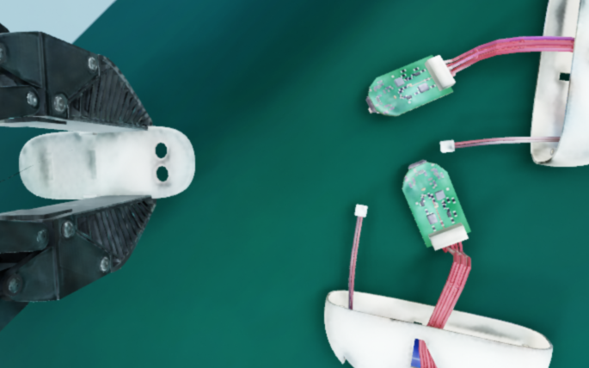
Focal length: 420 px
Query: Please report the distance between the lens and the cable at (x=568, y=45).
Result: 176 millimeters
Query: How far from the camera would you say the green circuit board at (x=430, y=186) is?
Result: 202 millimeters
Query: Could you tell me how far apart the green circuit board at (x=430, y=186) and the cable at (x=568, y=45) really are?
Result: 80 millimeters
